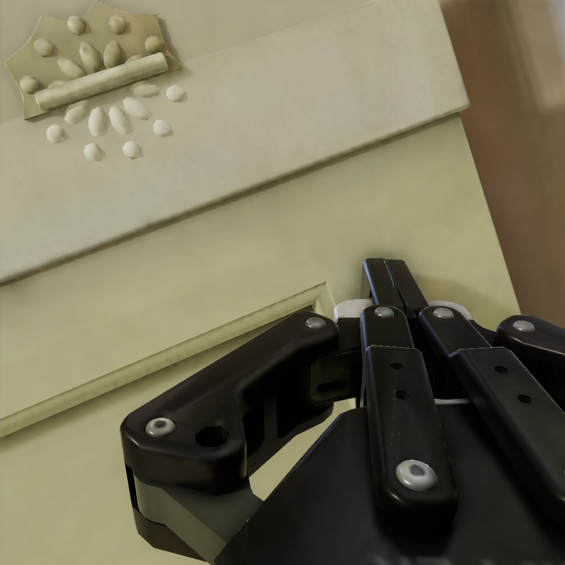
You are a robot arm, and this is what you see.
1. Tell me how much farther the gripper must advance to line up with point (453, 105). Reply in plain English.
2.9 centimeters in the pointing direction.
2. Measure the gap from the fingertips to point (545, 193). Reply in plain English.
About 14.7 centimeters from point (545, 193).
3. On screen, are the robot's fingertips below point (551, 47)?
Yes.
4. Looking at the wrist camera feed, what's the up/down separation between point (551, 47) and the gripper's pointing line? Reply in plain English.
It's 7.5 centimeters up.
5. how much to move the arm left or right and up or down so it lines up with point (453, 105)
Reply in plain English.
Just 2.5 centimeters right and 5.7 centimeters up.
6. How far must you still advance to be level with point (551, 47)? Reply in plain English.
Approx. 9.6 centimeters.
